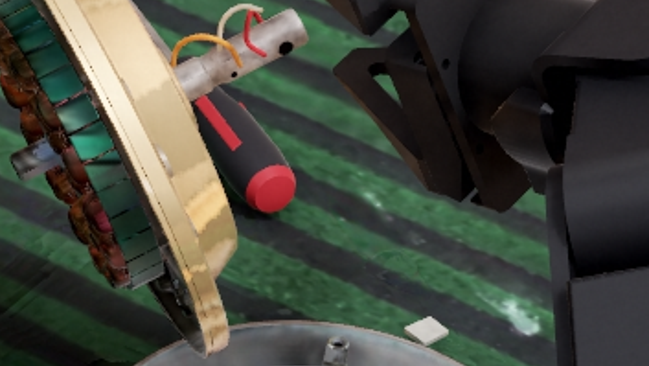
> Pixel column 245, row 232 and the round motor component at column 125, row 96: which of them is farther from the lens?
Pixel column 245, row 232.
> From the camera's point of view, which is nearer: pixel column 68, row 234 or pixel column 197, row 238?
Pixel column 197, row 238.
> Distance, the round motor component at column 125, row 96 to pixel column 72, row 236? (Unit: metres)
0.32 meters.
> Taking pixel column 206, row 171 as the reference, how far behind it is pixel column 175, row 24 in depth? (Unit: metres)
0.41 meters.
